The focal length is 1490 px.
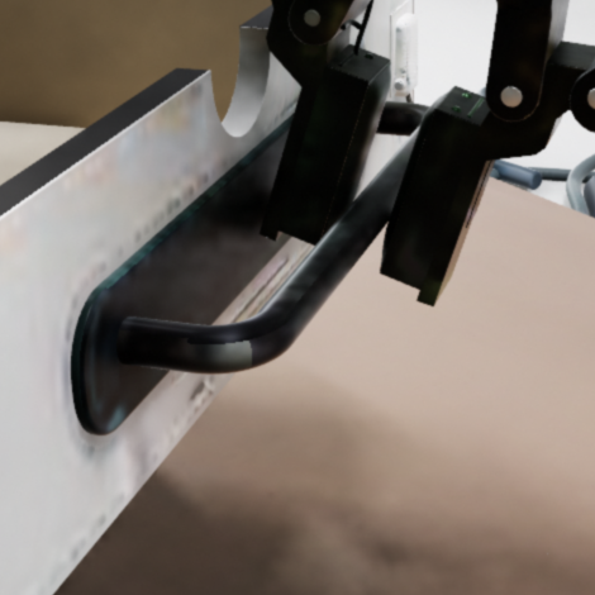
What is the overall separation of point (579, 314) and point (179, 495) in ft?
0.738

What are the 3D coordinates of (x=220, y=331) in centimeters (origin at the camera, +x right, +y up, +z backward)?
(-1.6, -0.7, -30.3)

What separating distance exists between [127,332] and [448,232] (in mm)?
92

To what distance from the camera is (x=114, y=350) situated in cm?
30.6

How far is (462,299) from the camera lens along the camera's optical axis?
69.7cm

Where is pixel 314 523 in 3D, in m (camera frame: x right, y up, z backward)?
(0.006, -0.080, -0.526)

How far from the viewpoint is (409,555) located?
506 millimetres

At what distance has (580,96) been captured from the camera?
331mm

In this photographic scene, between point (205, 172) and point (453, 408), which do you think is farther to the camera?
point (453, 408)

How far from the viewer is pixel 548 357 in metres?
0.639

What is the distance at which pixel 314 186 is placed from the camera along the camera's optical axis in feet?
1.203

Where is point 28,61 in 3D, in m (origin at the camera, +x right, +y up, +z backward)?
(-0.100, 0.088, -0.558)

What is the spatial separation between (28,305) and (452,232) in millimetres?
123

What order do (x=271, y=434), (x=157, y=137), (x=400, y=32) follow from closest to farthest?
1. (x=157, y=137)
2. (x=400, y=32)
3. (x=271, y=434)

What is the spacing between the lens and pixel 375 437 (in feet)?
1.905

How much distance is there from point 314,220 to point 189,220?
0.044m

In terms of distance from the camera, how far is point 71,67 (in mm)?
553

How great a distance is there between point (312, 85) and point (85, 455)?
0.108 metres

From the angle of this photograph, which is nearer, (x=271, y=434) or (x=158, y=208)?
(x=158, y=208)

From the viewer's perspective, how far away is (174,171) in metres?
0.331

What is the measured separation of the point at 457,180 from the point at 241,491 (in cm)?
22.5

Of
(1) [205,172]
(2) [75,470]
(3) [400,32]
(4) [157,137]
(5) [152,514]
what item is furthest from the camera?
(5) [152,514]
